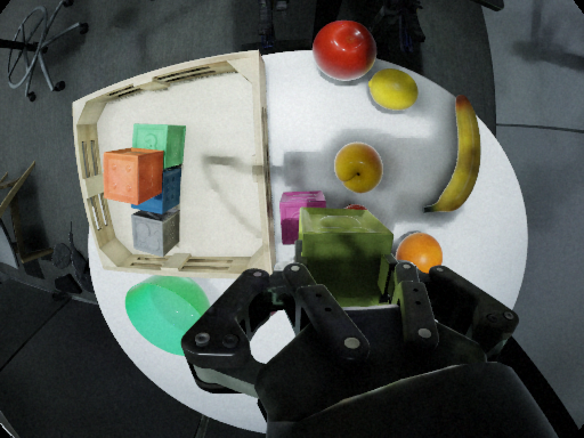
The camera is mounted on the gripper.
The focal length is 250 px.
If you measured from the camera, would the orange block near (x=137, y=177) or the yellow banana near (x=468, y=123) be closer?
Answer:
the orange block
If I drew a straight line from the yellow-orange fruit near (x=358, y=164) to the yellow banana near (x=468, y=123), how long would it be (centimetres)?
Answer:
around 18.0 centimetres
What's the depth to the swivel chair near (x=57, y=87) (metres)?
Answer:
around 0.842 metres
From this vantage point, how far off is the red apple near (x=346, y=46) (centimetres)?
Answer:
around 20.6 centimetres
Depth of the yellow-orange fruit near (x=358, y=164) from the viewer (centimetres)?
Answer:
around 25.9 centimetres
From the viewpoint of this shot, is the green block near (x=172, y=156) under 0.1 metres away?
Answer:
no
